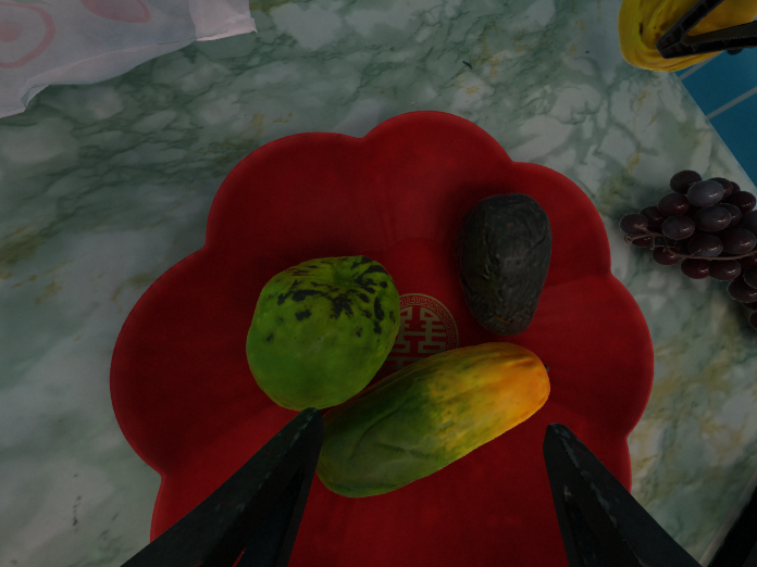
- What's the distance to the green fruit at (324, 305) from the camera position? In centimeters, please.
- 10.2 centimeters
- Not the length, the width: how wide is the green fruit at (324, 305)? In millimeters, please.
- 58 millimeters
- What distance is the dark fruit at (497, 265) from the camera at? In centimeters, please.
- 14.2 centimeters
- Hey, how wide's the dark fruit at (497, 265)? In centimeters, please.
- 5.1 centimeters
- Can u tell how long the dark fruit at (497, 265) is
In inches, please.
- 3.2 inches
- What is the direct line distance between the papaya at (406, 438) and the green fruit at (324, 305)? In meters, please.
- 0.072 meters
